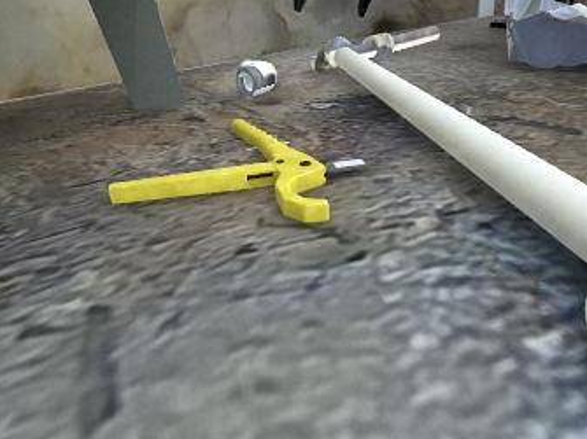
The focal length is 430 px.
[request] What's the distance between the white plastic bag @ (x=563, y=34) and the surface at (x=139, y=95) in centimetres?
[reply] 54.1
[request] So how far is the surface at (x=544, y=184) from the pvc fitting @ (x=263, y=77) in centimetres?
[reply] 41.0
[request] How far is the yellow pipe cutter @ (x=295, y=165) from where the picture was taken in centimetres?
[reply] 32.1
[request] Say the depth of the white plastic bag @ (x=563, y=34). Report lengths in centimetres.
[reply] 52.6
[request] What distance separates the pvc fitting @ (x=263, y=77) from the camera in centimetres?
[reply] 56.3
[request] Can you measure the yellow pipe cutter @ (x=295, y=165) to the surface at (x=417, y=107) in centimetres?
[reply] 12.7
